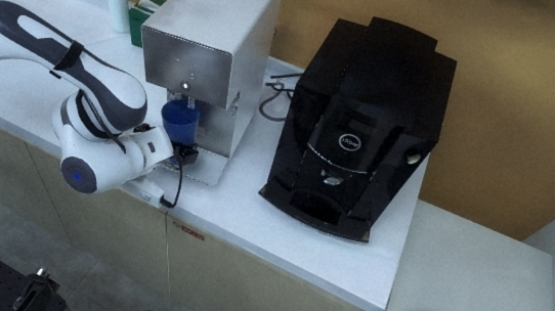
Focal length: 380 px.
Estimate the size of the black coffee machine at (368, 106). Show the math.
Real size ~ 48.6 cm
Edge pixels: (325, 232), (398, 22)
Apparent size = sqrt((398 - 325)**2 + (232 - 22)**2) = 222 px
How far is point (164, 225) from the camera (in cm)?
106.7
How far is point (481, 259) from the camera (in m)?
1.086
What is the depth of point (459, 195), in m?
1.282
